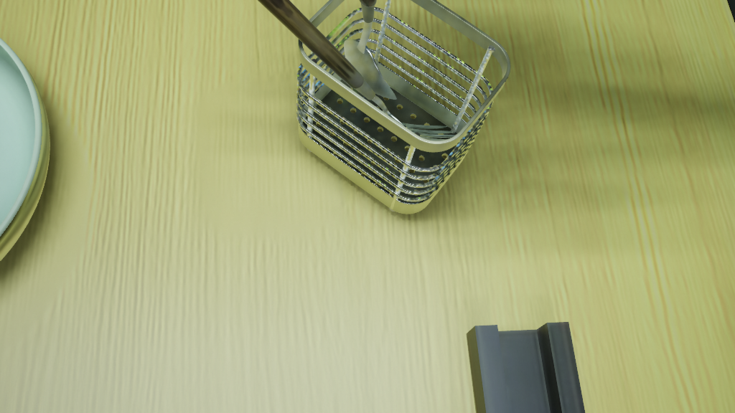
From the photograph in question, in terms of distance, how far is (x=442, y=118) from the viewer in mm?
446

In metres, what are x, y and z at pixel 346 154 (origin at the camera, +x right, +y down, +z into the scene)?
(-0.014, -0.033, 0.432)

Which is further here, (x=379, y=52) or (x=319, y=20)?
(x=379, y=52)

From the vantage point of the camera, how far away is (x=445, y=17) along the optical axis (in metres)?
0.371

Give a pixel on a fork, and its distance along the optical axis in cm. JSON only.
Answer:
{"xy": [341, 65], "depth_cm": 35.6}

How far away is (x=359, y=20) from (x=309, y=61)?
0.254 ft

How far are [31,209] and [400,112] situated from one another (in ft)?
0.755

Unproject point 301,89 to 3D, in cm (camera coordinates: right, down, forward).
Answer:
(-3.6, -6.5, 37.2)

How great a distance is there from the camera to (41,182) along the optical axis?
1.263 feet

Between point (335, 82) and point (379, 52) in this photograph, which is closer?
point (335, 82)

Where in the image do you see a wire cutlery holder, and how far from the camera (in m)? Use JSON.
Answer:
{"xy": [307, 113], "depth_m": 0.390}

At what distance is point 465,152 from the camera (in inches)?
16.32

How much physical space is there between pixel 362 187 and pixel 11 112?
0.224 metres

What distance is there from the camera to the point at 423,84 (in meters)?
0.431

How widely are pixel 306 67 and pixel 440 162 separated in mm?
124

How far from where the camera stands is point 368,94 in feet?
1.243

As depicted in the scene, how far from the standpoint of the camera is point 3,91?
0.426 m

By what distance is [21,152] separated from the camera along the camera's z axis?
0.412m
